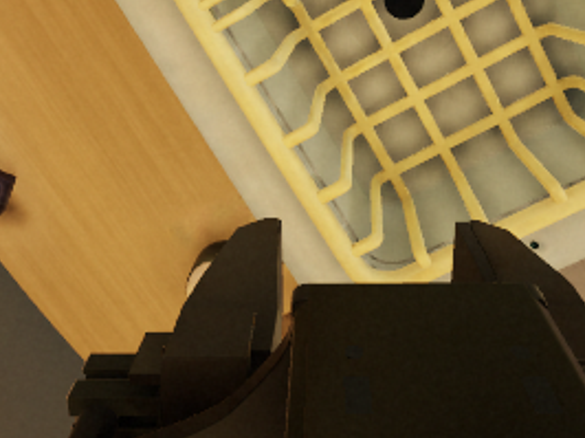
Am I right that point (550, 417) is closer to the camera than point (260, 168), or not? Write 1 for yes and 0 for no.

1

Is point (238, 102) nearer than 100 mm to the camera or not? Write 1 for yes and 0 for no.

0

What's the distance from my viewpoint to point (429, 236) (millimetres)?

~244 mm.

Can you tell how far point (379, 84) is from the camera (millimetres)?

~256 mm.

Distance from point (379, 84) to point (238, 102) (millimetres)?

~81 mm.

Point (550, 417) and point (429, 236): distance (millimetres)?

~196 mm.

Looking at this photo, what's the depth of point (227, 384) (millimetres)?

~92 mm.

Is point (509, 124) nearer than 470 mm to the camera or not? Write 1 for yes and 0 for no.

1

